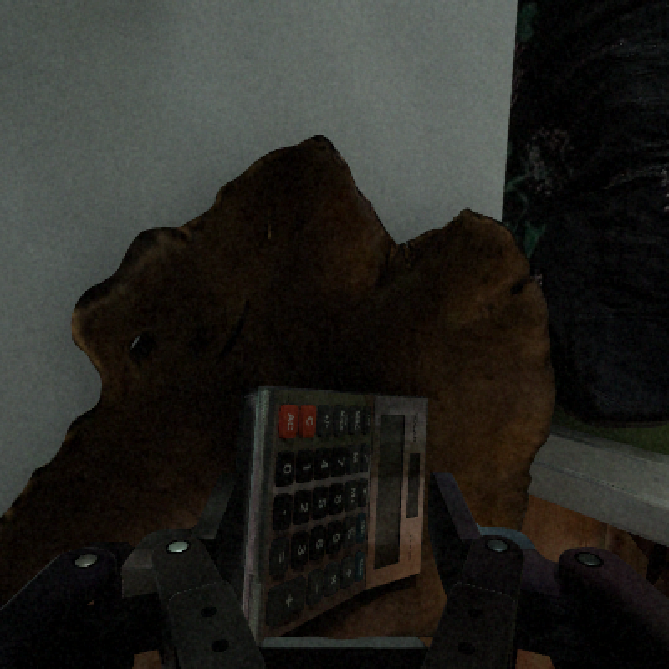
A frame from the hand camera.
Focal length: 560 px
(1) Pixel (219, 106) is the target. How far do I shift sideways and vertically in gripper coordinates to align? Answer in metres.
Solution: 0.048 to the left; 0.133 up
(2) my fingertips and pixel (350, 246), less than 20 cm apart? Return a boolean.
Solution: true
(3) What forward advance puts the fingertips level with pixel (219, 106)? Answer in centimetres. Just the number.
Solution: 9.1
